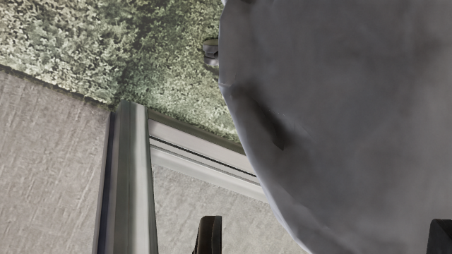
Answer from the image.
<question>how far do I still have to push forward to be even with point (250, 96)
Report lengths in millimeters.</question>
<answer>roughly 107 millimeters</answer>
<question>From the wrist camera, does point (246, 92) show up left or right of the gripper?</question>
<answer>left</answer>
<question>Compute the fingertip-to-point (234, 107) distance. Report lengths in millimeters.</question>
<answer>roughly 113 millimeters</answer>
